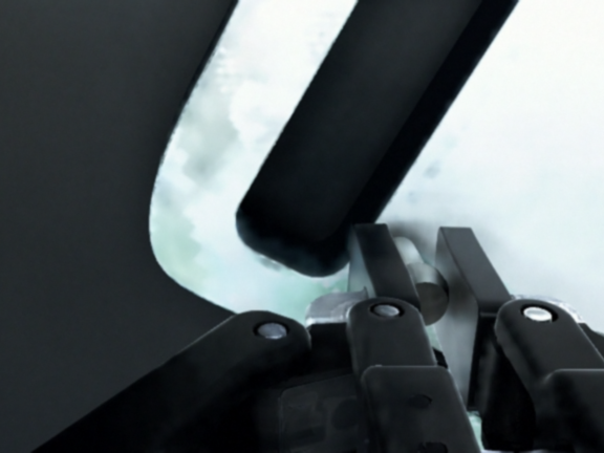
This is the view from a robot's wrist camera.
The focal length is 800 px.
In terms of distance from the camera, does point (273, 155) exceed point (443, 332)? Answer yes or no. yes
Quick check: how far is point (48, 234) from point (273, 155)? 2.4 inches
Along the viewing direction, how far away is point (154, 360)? 8.5 inches
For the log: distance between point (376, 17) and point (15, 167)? 3.7 inches
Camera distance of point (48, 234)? 7.8 inches
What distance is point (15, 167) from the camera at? 7.6 inches
